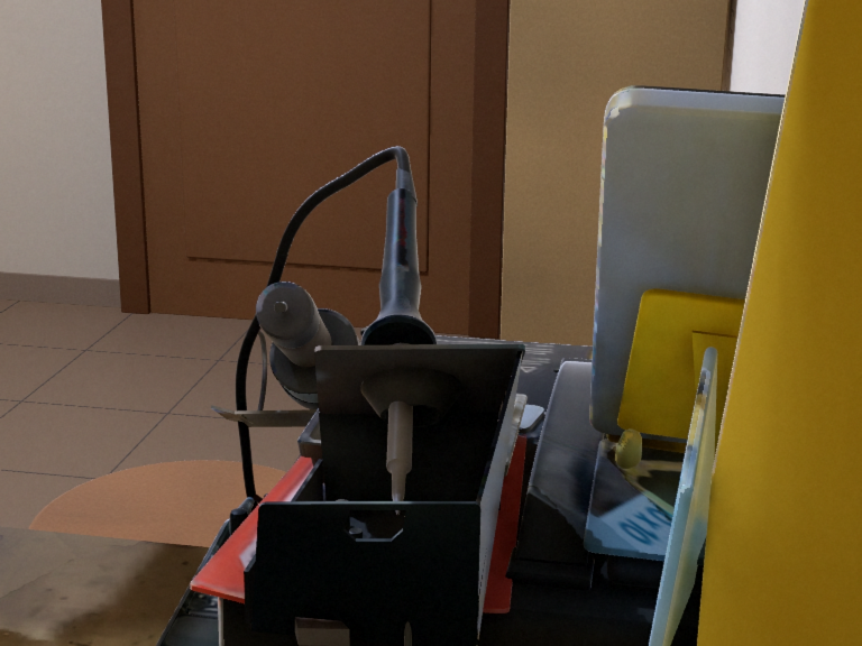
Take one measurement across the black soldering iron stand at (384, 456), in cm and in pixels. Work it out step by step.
Actual size ≈ 9.2 cm
Endpoints: (356, 640), (402, 345)
Size in pixels = √((402 - 356)² + (640 - 345)²) = 299 px
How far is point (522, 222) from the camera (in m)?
2.020
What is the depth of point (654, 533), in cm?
43.2
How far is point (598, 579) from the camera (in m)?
0.435
